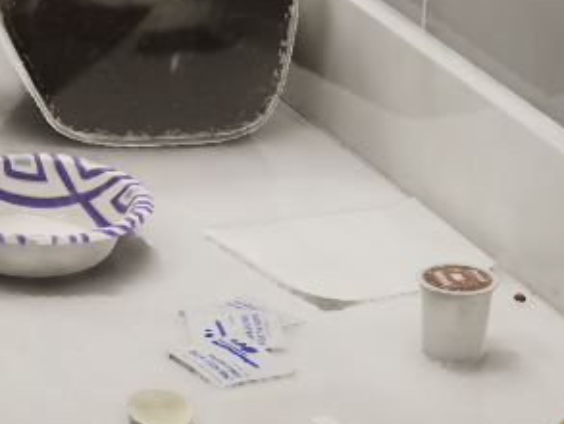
How far into the scene is the surface at (x=449, y=51), counting from the camera? About 2.45 m.
is the surface at (x=72, y=351) closer than 1.2 m to the camera
Reply YES or NO. NO
how far is it the surface at (x=449, y=51) to the surface at (x=72, y=351) Best guess: 0.37 m.
Given 1 m, is the surface at (x=437, y=162) nearer the camera than that? Reply YES or NO. NO
